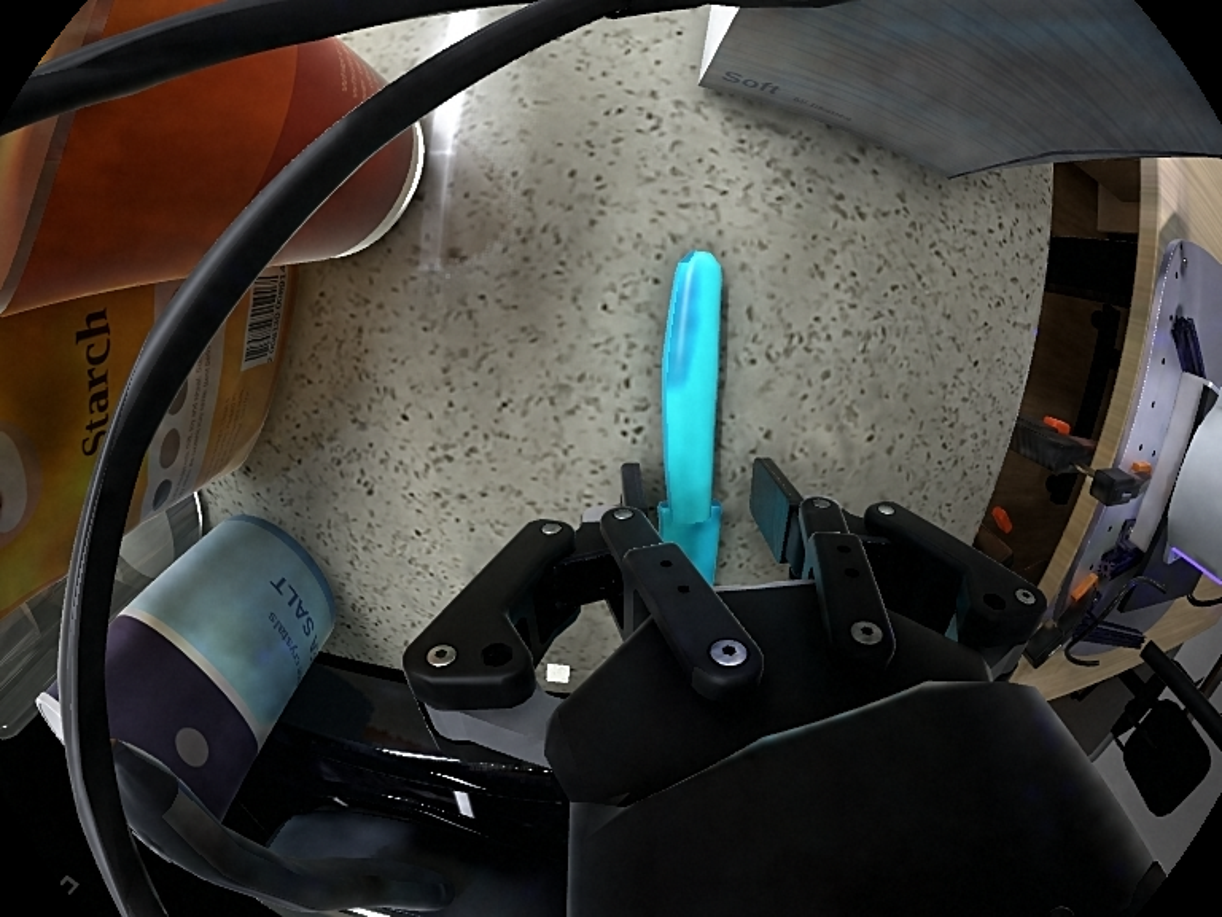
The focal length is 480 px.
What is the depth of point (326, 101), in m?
0.070
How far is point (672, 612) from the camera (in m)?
0.080
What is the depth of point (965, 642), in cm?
7.8
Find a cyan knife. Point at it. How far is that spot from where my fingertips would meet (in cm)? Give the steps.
Where the fingertips would meet: at (696, 483), depth ≈ 17.0 cm
Cyan knife: at (697, 358), depth ≈ 15.1 cm
Ahead = object depth - fingertip depth = 15.1 - 17.0 = -1.9 cm
Right of the fingertips ≈ -0.2 cm
Down from the fingertips ≈ -4.1 cm
Distance = √(ahead² + right² + down²) = √((-1.9)² + (-0.2)² + (-4.1)²) = 4.5 cm
